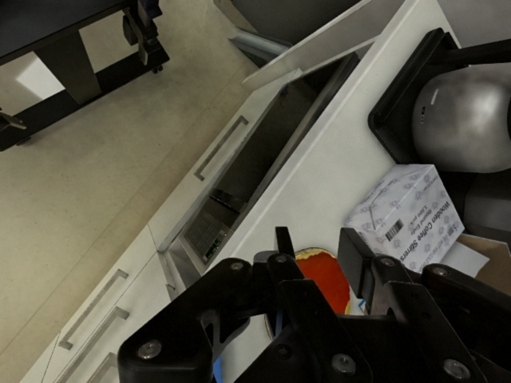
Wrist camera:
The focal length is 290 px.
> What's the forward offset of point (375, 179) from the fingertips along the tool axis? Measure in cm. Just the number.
31.3
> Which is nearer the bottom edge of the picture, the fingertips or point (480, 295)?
point (480, 295)
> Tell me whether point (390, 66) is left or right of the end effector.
right
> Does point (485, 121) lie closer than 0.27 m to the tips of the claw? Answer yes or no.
no
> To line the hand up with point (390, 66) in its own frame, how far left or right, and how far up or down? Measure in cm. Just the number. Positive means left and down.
-18.2, -14.5
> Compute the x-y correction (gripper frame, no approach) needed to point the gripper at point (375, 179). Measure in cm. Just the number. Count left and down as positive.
-16.3, 3.3
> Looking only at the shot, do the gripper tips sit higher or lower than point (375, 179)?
lower
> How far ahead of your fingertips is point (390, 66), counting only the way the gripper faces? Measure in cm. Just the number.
34.9
